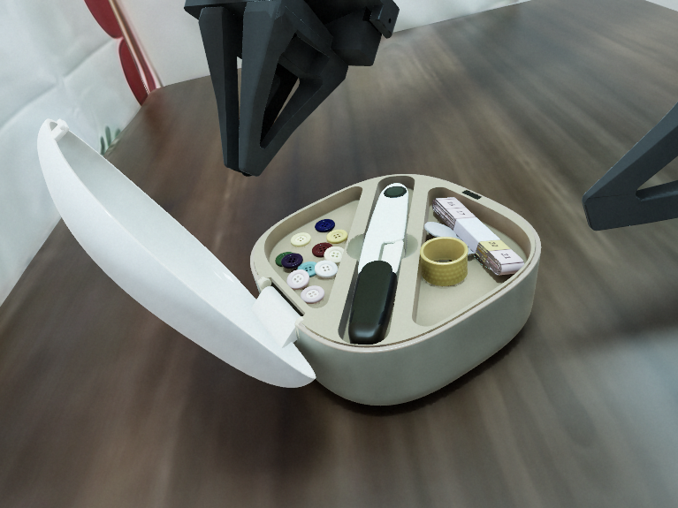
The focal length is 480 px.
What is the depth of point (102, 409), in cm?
24.3
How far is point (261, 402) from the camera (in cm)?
22.5
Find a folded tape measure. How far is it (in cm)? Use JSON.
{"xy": [445, 210], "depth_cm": 23.7}
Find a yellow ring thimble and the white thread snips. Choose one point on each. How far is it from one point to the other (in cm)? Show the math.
Yellow ring thimble: pixel (439, 269), depth ≈ 20.3 cm
White thread snips: pixel (388, 226), depth ≈ 23.3 cm
Offset across the image ≈ 2.7 cm
Depth offset = 23.3 − 20.3 = 3.0 cm
Straight-line distance = √(offset across the image² + depth offset²) = √(2.7² + 3.0²) = 4.0 cm
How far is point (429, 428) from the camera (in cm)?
19.7
